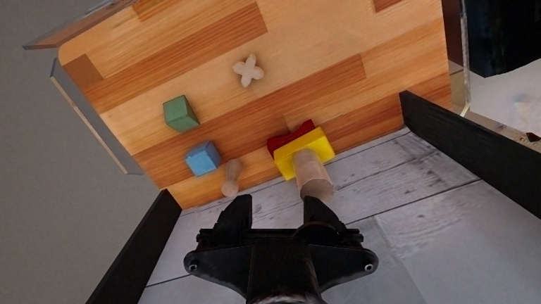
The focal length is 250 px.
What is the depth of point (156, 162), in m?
0.326
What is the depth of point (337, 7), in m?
0.252
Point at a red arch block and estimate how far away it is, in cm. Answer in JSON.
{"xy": [277, 143], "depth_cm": 28.4}
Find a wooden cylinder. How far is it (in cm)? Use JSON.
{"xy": [311, 177], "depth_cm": 20.3}
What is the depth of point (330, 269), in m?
0.130
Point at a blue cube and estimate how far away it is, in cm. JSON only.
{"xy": [200, 165], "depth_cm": 29.5}
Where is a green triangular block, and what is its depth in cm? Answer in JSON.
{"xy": [184, 116], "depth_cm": 27.8}
